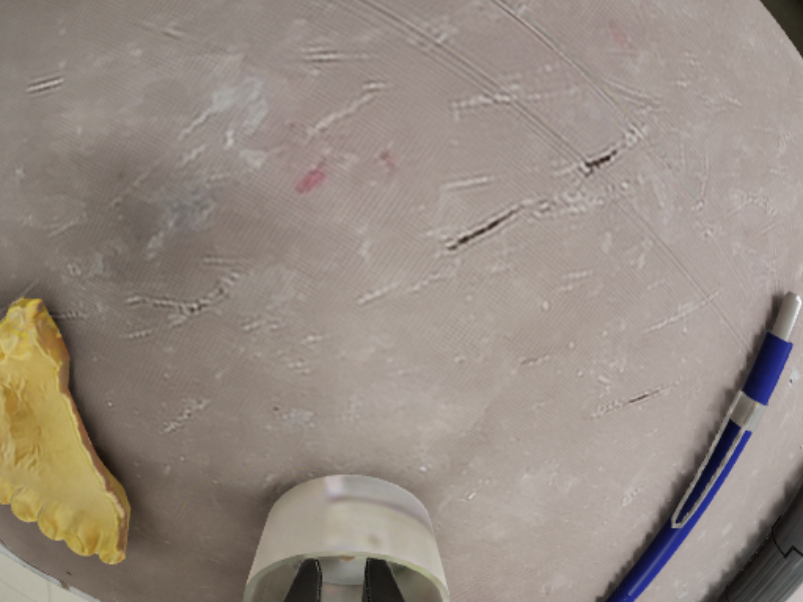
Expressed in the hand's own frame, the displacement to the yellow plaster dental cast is 8.0 cm left, 3.9 cm up and 0.6 cm forward.
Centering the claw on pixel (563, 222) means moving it 4.1 cm right and 7.6 cm up.
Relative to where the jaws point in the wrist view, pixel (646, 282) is 6.5 cm up.
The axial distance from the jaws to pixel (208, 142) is 1.5 cm.
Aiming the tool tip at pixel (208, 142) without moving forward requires 2.4 cm left and 8.9 cm up.
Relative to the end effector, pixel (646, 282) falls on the right.
